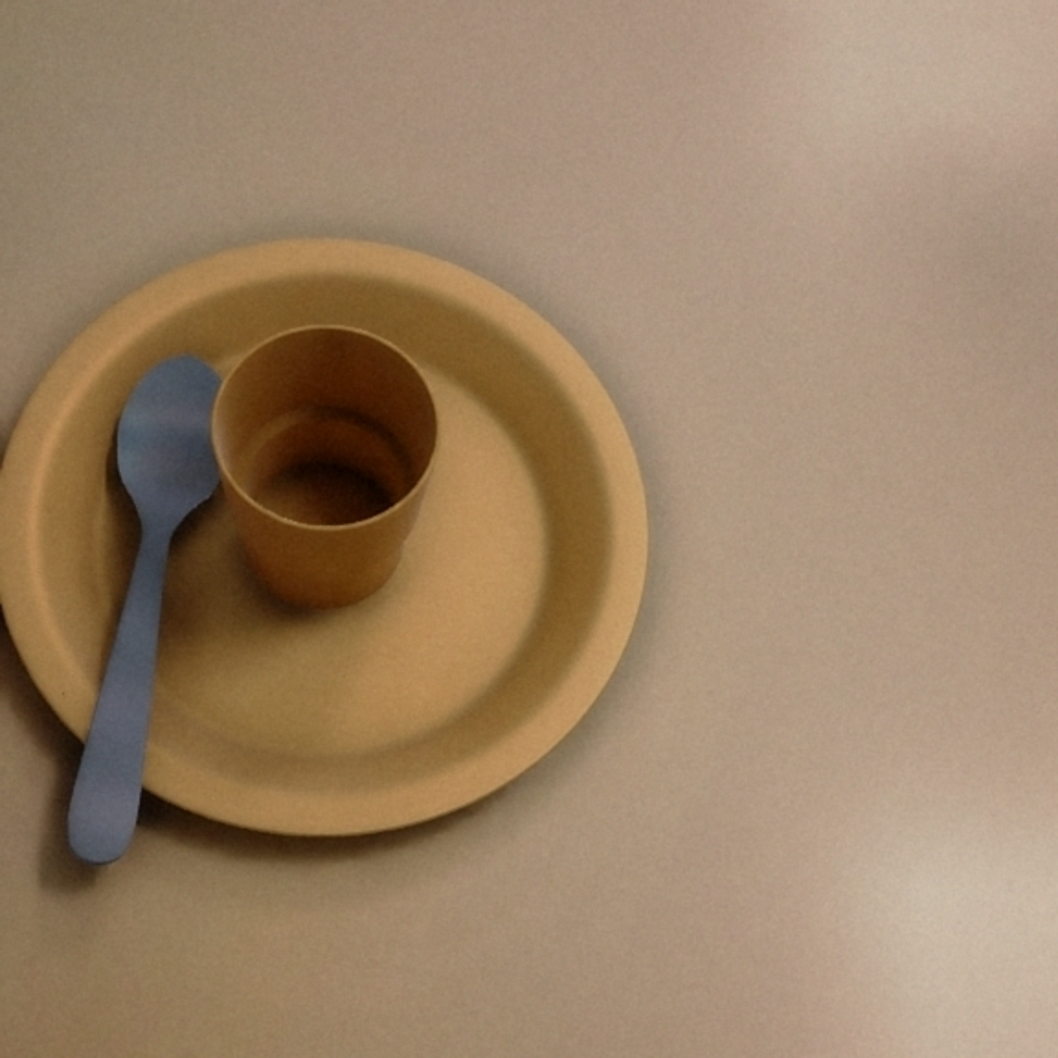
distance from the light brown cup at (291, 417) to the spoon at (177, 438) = 4 cm
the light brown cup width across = 5 cm
